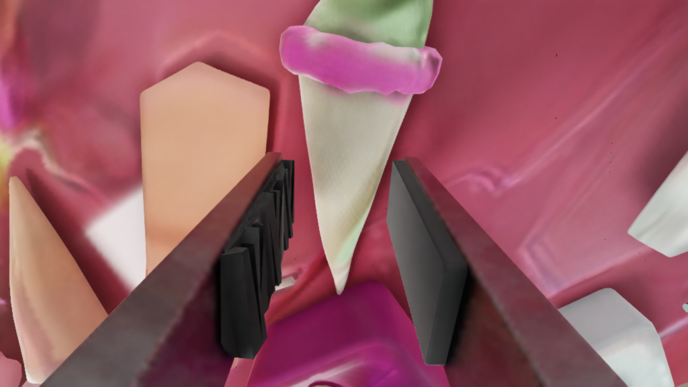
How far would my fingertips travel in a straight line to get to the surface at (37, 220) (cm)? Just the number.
10.7

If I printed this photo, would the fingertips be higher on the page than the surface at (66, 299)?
yes

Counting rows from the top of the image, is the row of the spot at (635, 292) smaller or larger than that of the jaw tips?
larger

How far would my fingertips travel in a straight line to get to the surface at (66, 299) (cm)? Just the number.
10.6

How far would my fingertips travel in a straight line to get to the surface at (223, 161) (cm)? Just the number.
4.4

